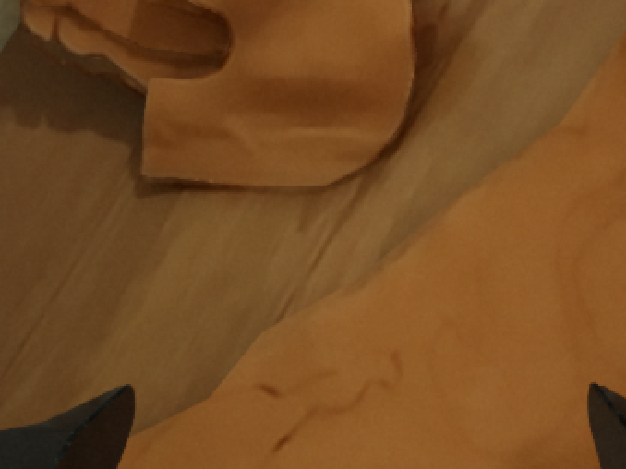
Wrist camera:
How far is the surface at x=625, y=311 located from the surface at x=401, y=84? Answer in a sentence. From the surface at x=625, y=311 to the surface at x=401, y=84 it is 0.114 m.
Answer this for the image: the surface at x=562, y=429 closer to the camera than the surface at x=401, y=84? yes
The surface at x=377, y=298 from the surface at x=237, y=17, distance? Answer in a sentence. The straight-line distance between the surface at x=377, y=298 and the surface at x=237, y=17 is 0.113 m.
